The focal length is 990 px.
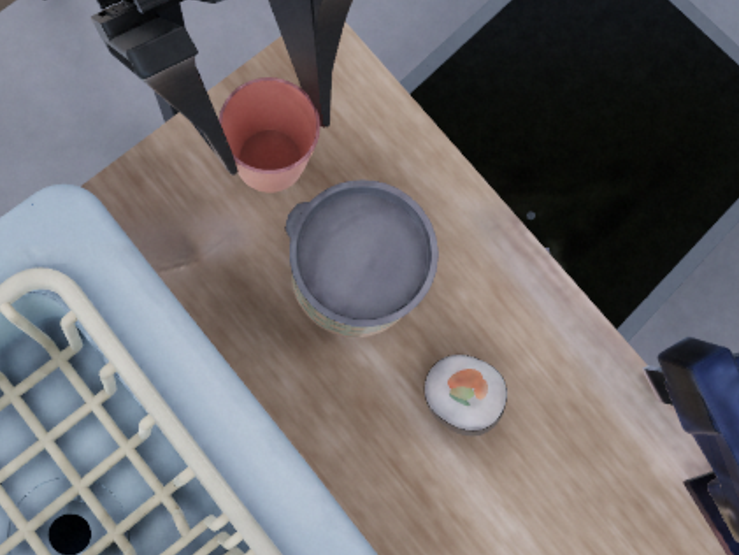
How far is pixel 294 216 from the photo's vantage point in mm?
439

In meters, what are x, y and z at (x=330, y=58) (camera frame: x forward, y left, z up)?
(0.396, 0.016, 0.089)

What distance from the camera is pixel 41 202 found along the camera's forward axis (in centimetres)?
40.2

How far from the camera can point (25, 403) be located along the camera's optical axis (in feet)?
1.430

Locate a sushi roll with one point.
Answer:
[460,380]

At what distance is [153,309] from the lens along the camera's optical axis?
399 millimetres

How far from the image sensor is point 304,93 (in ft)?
1.421

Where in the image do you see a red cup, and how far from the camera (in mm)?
(257, 129), 477 mm

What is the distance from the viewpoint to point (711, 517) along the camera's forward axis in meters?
0.480

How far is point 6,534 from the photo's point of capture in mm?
431

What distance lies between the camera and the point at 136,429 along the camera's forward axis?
44.3cm
